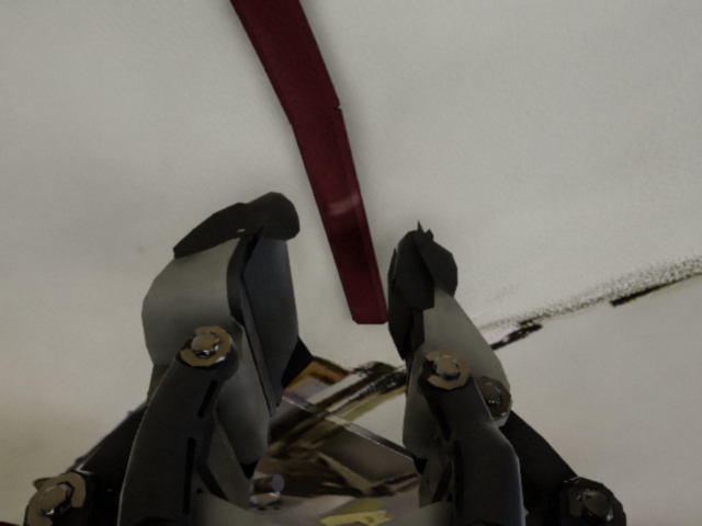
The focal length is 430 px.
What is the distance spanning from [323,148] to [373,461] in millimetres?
200

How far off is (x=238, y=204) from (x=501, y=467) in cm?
7.3

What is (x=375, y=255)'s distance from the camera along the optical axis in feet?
0.495

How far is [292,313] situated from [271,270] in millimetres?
25

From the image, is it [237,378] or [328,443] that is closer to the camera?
[237,378]

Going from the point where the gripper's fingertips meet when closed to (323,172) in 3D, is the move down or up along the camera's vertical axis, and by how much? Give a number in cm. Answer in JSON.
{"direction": "up", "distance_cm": 2.3}

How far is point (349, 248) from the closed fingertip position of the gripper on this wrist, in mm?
17

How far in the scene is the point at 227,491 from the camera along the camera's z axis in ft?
0.263

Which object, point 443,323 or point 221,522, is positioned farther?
point 443,323

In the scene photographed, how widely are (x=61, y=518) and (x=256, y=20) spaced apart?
4.25 inches

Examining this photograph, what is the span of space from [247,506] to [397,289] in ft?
0.199

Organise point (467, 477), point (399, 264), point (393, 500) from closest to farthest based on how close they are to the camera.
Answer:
point (467, 477)
point (399, 264)
point (393, 500)

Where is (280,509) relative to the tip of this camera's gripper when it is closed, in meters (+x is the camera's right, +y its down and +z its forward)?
(-0.046, 0.171, 0.159)

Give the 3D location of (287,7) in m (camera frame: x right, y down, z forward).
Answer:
(-0.015, -0.060, 0.100)

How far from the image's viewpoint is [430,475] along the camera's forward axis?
0.081 meters

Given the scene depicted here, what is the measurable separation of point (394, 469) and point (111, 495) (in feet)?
0.703

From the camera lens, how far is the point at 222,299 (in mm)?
83

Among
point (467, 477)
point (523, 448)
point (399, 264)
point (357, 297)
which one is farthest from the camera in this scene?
point (357, 297)

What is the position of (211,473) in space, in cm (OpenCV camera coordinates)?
(-2.3, 3.5, 7.0)

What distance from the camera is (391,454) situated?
24.7 cm

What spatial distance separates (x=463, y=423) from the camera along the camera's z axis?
0.235 ft

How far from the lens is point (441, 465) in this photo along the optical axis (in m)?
0.070

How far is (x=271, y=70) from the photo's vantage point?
11.0 centimetres

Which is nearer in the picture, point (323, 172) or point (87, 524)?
point (87, 524)

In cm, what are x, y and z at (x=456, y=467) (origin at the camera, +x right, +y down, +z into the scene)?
(1.6, 3.1, 6.5)

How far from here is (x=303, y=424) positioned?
0.733ft

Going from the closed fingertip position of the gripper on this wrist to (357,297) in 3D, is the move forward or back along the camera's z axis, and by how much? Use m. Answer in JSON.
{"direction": "forward", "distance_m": 0.033}
